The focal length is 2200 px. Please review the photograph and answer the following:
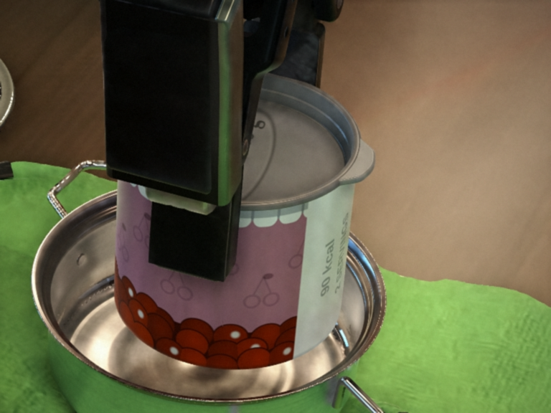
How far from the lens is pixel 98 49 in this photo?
2.527ft

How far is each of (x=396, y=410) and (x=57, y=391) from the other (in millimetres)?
94

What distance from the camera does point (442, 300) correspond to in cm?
67.4

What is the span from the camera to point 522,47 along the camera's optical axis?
0.798 meters

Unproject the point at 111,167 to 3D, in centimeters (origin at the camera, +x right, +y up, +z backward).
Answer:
(-3.9, 0.9, -52.1)

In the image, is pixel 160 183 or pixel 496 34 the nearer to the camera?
pixel 160 183

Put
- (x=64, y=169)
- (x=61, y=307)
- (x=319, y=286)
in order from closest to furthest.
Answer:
(x=319, y=286)
(x=61, y=307)
(x=64, y=169)

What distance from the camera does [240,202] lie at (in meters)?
0.557

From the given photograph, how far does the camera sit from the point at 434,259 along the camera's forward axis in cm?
69.1

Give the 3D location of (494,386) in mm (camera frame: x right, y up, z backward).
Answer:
(64, -52, -643)

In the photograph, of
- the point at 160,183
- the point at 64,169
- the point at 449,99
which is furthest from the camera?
the point at 449,99

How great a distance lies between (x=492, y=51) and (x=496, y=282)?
13.5 cm

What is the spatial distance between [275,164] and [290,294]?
0.035 meters

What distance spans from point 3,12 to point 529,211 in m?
0.204

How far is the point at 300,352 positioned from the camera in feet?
1.955

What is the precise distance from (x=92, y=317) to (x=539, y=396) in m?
0.132

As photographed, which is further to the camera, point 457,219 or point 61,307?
point 457,219

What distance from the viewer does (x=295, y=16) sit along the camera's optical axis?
0.597 meters

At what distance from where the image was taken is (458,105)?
2.503 feet

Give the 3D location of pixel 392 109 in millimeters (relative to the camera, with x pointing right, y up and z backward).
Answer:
(40, 33, -757)

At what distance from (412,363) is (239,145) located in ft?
0.501

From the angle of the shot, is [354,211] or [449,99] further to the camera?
[449,99]

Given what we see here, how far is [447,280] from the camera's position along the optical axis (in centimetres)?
68.0
